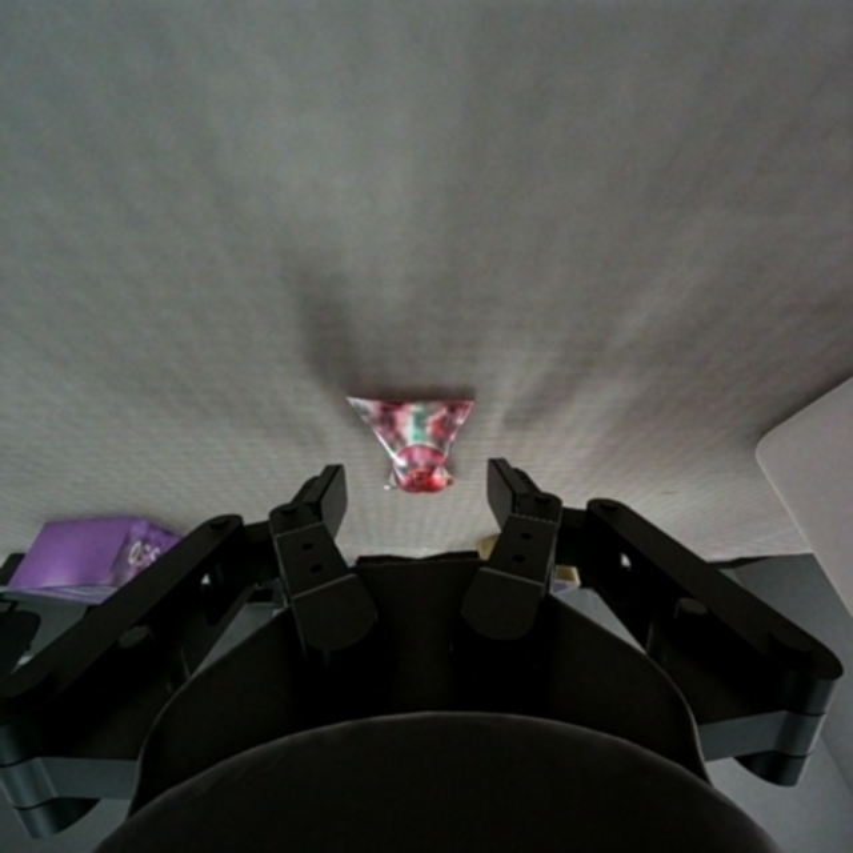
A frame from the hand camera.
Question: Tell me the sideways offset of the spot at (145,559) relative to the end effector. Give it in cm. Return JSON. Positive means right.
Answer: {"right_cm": -19}

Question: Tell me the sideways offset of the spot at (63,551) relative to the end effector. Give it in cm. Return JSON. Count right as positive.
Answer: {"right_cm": -24}

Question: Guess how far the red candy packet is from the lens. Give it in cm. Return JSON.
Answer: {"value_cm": 15}

